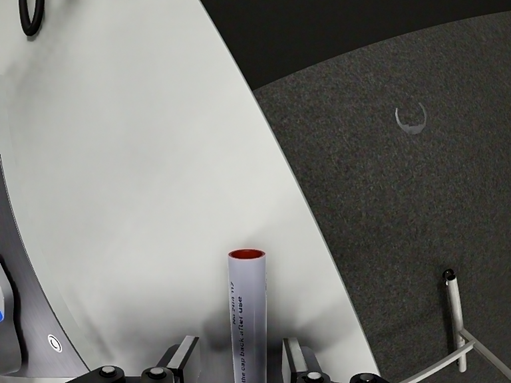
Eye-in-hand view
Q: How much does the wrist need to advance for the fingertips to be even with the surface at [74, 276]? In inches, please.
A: In the pointing direction, the distance still to close between the jaws and the surface at [74, 276] is 0.3 inches.
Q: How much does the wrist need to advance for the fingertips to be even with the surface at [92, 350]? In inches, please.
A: In the pointing direction, the distance still to close between the jaws and the surface at [92, 350] is 0.7 inches.
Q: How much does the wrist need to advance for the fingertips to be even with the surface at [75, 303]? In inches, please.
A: In the pointing direction, the distance still to close between the jaws and the surface at [75, 303] is 0.5 inches.
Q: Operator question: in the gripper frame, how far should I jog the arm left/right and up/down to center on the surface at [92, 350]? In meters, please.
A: The alignment correction needed for the surface at [92, 350] in the gripper's own frame is 0.108 meters to the left and 0.024 meters down.
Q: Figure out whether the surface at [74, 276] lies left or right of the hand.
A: To grasp the surface at [74, 276], the jaws have to slide left.
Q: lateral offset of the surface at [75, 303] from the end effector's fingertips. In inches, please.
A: The off-center distance of the surface at [75, 303] from the gripper centerline is 4.5 inches to the left.
